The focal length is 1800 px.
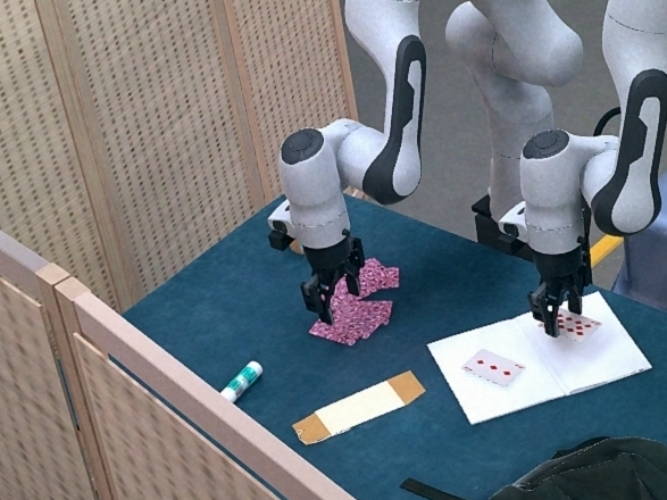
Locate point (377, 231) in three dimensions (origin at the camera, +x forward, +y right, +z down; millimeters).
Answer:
(3196, 79, -33)

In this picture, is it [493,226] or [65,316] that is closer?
[65,316]

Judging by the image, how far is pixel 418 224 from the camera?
3.194m

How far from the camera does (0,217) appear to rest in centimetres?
339.3

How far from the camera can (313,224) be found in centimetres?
277.3

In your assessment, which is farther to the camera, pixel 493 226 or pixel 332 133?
pixel 493 226

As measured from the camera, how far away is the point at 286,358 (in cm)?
294.2

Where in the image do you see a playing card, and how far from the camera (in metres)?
[351, 327], 2.973 metres

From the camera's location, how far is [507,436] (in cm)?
271.0

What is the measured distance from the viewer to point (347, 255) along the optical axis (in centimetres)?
284.3

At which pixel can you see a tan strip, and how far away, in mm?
(308, 428), 2790 mm

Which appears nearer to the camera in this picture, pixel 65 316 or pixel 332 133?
pixel 65 316

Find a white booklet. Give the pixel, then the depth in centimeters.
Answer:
(599, 364), 280.5 centimeters

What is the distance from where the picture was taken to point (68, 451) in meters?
1.564

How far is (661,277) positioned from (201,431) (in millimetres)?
858

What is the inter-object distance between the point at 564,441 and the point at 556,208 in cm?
34.8

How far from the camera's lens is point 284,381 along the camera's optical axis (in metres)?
2.896

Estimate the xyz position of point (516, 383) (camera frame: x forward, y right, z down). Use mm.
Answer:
(2799, 285, 208)

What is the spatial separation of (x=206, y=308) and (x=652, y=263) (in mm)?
774

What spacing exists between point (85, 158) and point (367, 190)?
93.8 centimetres
